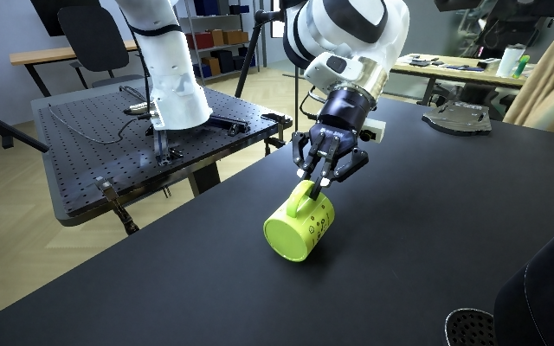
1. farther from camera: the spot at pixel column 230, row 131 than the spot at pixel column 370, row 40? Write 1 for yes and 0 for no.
1
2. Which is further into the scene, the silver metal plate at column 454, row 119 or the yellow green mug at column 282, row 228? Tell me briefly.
The silver metal plate.
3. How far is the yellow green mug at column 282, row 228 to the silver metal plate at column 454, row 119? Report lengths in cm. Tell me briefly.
Just about 76.0 centimetres.
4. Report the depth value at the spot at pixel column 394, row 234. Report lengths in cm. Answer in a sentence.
I'd say 42.6 centimetres.
